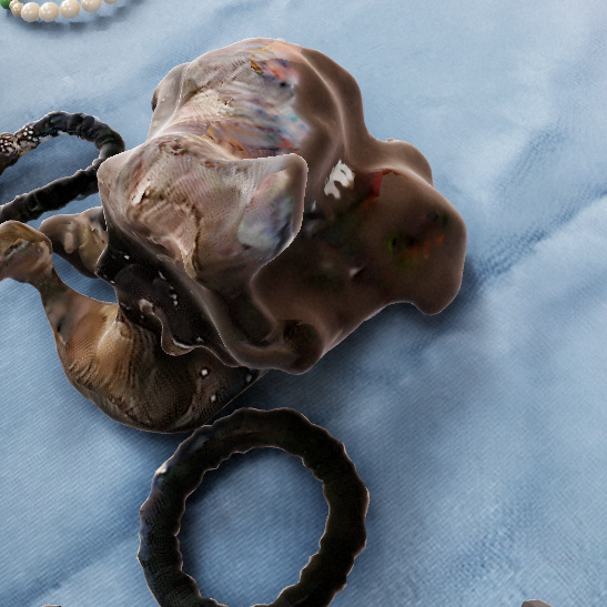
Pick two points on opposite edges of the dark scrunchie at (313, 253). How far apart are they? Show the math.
Physical size ~ 10.6 cm
Opposite edges: (79, 393), (370, 133)
Apparent size = sqrt((370 - 79)**2 + (393 - 133)**2) = 390 px
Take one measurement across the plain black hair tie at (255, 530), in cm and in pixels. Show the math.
Physical size ~ 5.2 cm
Opposite edges: (171, 457), (333, 599)
Apparent size = sqrt((333 - 171)**2 + (599 - 457)**2) = 215 px
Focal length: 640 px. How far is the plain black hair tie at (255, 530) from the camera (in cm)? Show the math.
Depth = focal length * physical size / apparent size = 640 * 5.2 / 215 = 15.5 cm
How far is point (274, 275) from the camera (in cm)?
13.8
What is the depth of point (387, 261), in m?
0.154
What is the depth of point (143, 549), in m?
0.149
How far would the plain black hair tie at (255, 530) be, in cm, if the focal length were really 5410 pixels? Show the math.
Depth = focal length * physical size / apparent size = 5410 * 5.2 / 215 = 130.8 cm
